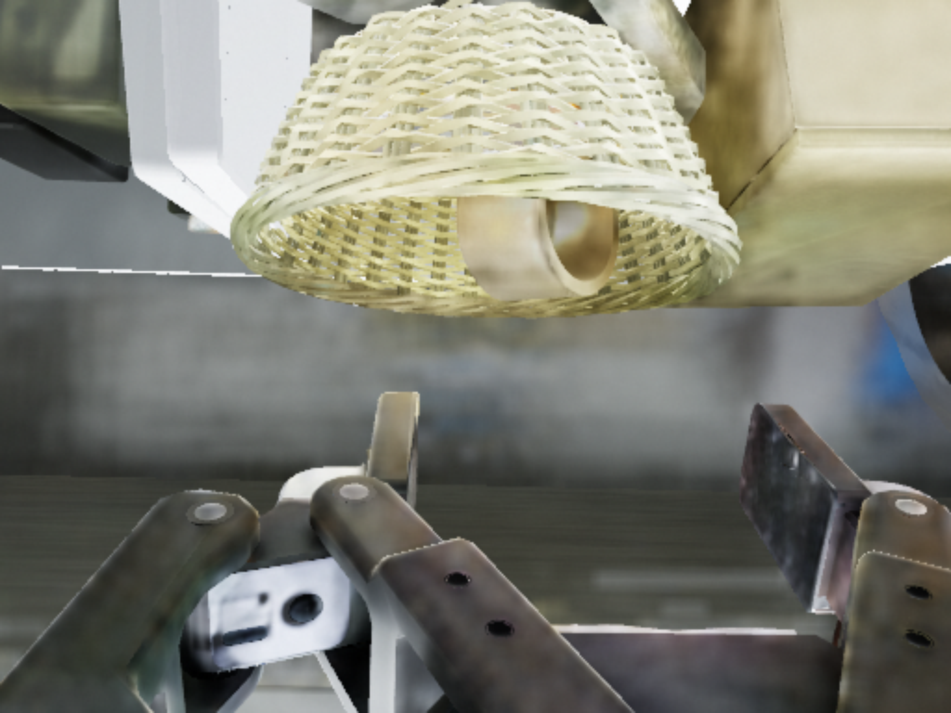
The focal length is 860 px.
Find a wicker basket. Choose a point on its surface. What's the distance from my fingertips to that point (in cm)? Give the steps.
Where the fingertips would meet: pixel (576, 431), depth ~ 17.1 cm
Wicker basket: pixel (625, 88), depth ~ 22.8 cm
Ahead = object depth - fingertip depth = 22.8 - 17.1 = 5.7 cm
Right of the fingertips ~ 2.0 cm
Down from the fingertips ~ -8.6 cm
Total distance = sqrt(ahead**2 + right**2 + down**2) = sqrt(5.7**2 + 2.0**2 + (-8.6)**2) = 10.5 cm
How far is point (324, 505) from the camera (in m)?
0.113
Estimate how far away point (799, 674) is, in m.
0.090
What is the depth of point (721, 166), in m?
0.291
